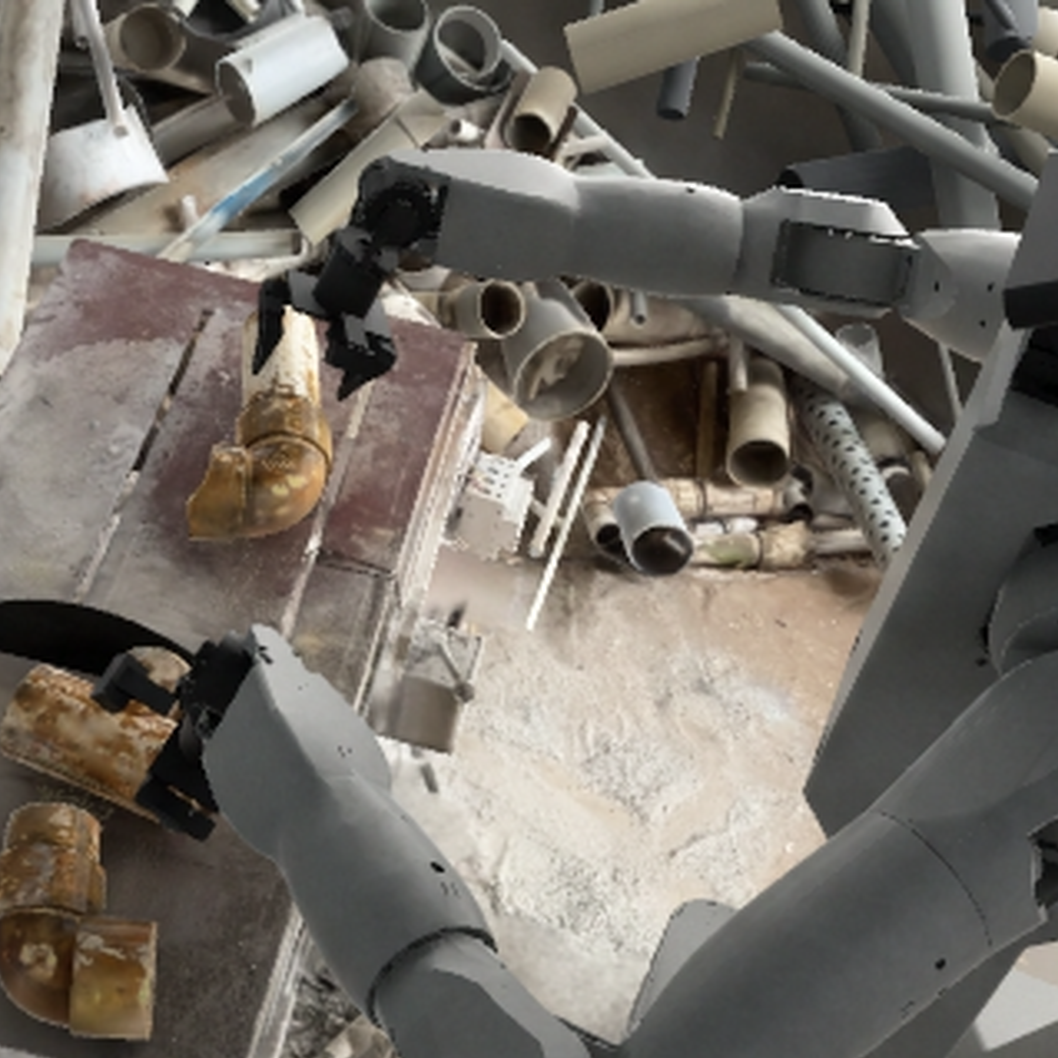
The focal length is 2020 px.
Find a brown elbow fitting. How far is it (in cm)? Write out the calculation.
Location: (38, 970)
Edges: (69, 806), (69, 1033)
Apparent span = 1033 - 806 = 227 px
Actual span: about 18.8 cm
Distance from the camera = focal length * actual span / apparent span = 2020 * 18.8 / 227 = 167.3 cm
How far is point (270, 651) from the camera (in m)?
1.47
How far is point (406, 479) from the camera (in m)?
2.03
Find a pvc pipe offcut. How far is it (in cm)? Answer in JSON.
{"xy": [572, 373], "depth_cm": 316.6}
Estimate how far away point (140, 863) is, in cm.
171.0
